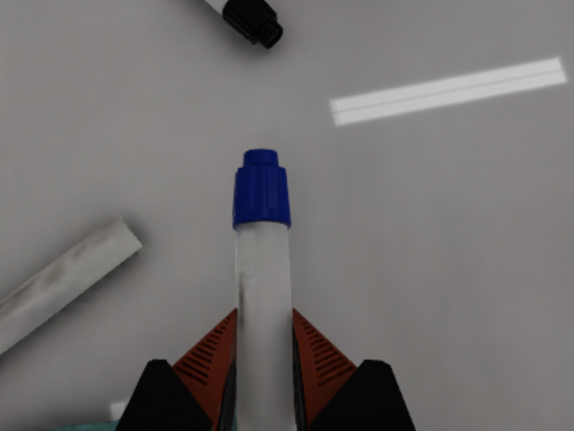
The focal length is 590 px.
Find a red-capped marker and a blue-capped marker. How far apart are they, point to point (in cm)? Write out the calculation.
Red-capped marker: at (49, 294), depth ≈ 25.0 cm
Blue-capped marker: at (273, 388), depth ≈ 18.1 cm
Difference across the image ≈ 9.2 cm
Depth difference = 25.0 − 18.1 = 6.9 cm
Distance = √(difference across the image² + depth difference²) = √(9.2² + 6.9²) = 11.5 cm
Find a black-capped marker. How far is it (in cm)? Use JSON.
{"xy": [234, 3], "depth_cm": 28.4}
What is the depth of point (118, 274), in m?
0.271
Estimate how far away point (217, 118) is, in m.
0.291
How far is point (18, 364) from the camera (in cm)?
26.1
